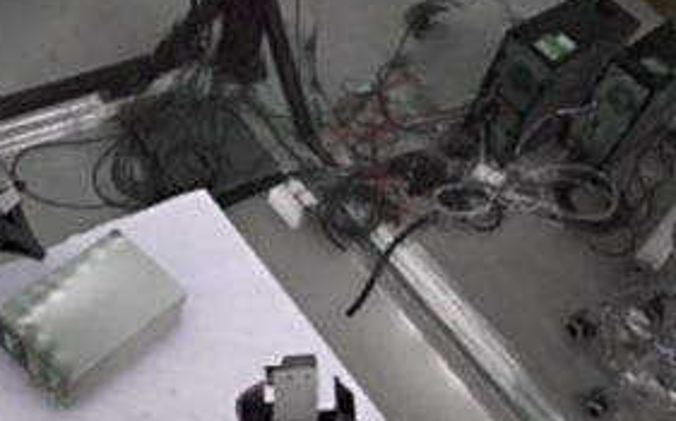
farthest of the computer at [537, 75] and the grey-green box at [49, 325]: The computer.
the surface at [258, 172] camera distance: 2.34 m.
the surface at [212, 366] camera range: 1.33 m.
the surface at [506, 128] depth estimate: 2.50 m.
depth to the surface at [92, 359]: 1.20 m.
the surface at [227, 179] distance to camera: 2.30 m.
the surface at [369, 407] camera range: 1.34 m.
